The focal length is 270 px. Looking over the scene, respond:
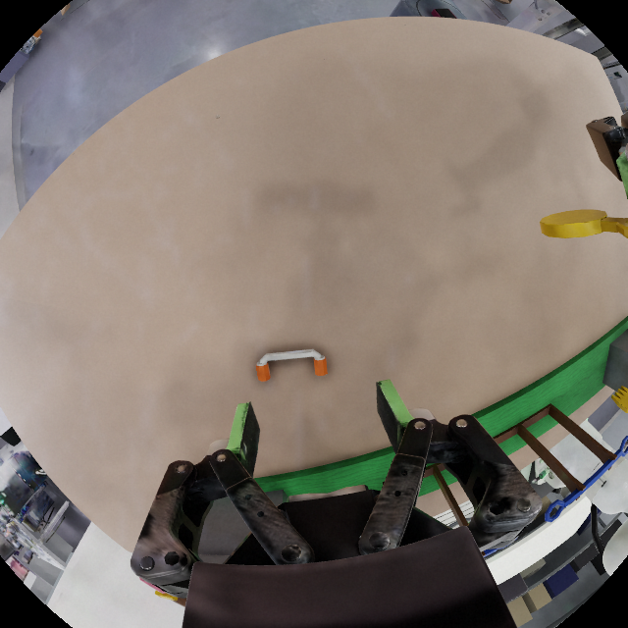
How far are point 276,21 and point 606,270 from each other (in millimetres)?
1515

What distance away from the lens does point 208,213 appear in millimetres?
183

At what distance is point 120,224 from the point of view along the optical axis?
0.179 m

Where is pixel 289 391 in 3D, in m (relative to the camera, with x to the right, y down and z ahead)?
(-0.020, 0.065, 0.224)

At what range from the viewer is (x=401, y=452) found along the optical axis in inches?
3.66

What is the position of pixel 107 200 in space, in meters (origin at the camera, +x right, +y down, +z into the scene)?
(-0.177, -0.097, 0.173)

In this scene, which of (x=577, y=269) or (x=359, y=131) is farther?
(x=577, y=269)

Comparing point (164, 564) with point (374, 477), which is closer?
point (164, 564)

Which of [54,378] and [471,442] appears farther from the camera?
[54,378]

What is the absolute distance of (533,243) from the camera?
19.9 cm

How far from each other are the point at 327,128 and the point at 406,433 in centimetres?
20.2

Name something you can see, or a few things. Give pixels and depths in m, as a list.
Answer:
- round tag [566, 220]: 0.077 m
- stand [512, 430]: 0.240 m

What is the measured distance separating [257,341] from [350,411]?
0.340 ft

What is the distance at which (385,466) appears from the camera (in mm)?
242

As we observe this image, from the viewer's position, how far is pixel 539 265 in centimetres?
20.5

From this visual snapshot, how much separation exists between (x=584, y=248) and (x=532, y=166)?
0.416ft

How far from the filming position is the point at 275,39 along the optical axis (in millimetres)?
144

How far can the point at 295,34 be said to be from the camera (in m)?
0.143
